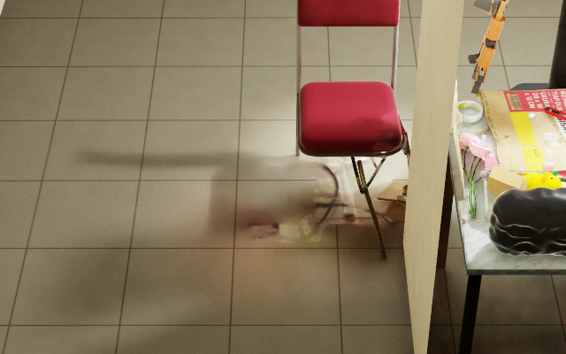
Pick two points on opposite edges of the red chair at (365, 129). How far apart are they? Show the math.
Physical span ≈ 41.2 cm
Edges: (296, 129), (404, 129)
Apparent span = 404 - 296 = 108 px
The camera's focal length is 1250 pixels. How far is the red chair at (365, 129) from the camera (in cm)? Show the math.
Depth = focal length * physical span / apparent span = 1250 * 41.2 / 108 = 476.9 cm
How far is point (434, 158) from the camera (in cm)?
380.1
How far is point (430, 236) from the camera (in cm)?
392.3
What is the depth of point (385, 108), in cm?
477.0
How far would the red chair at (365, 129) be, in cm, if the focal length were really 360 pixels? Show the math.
Depth = focal length * physical span / apparent span = 360 * 41.2 / 108 = 137.3 cm
